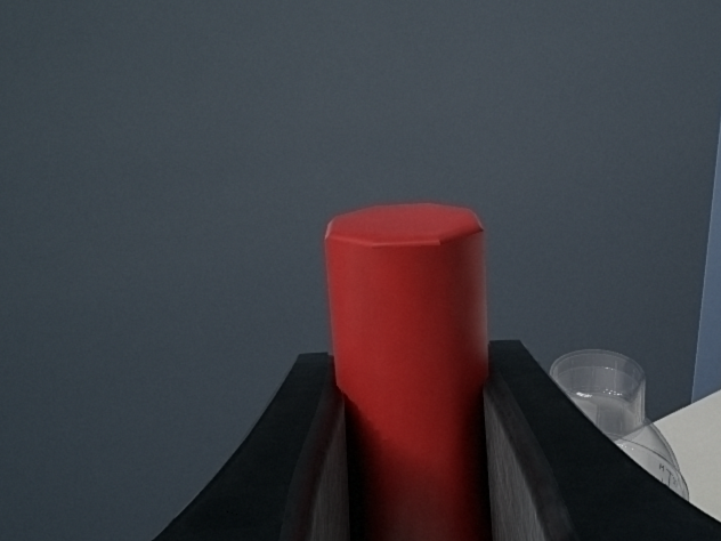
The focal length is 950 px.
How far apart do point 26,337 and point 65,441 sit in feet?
0.390

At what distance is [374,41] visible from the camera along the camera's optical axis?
937mm

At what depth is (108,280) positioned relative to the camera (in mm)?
910

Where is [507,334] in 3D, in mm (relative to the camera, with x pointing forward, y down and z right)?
(1139, 79, 179)

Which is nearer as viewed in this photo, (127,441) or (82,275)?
(82,275)

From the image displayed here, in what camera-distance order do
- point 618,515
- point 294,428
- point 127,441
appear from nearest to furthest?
point 618,515 → point 294,428 → point 127,441

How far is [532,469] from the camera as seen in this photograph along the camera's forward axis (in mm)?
90

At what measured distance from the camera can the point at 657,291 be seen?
122.3 centimetres

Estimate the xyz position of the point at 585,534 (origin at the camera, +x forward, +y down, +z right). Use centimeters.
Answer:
(7.7, 2.2, 1.9)

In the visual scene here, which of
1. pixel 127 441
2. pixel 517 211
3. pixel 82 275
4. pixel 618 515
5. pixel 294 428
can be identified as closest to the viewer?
pixel 618 515

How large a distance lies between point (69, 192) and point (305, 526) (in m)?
0.828

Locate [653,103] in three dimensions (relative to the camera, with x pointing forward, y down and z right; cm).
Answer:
(110.9, -20.0, 34.9)

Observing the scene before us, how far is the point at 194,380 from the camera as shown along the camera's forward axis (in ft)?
3.228

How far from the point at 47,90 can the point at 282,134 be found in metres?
0.215

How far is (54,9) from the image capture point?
811mm

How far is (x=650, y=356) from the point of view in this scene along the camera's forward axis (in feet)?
4.136

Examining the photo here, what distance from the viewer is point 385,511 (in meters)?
0.111

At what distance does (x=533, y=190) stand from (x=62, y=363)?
0.538m

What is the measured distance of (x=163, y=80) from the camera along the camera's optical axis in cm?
86.7

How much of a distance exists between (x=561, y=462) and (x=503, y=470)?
0.013 metres

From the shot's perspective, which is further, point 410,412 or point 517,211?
point 517,211

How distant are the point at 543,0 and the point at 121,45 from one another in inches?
17.29

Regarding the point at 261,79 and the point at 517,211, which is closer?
the point at 261,79
